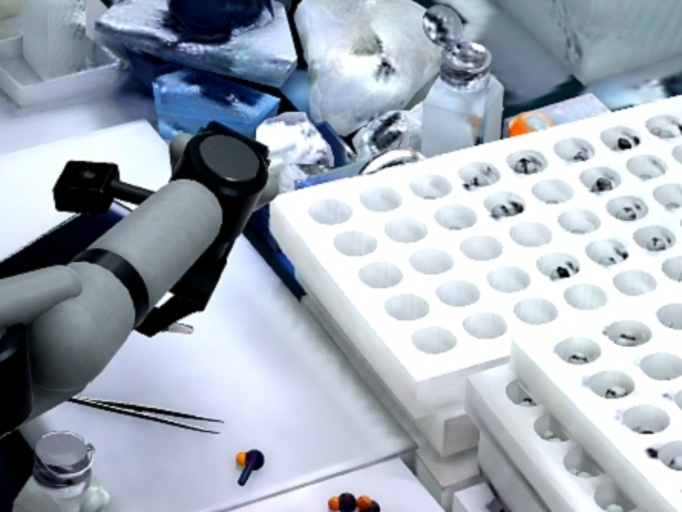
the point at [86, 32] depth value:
3.19 m
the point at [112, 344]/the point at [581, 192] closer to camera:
The point at [112, 344]
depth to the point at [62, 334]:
2.32 m
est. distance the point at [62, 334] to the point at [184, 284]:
0.31 m
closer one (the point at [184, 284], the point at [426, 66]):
The point at [184, 284]
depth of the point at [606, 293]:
2.76 m
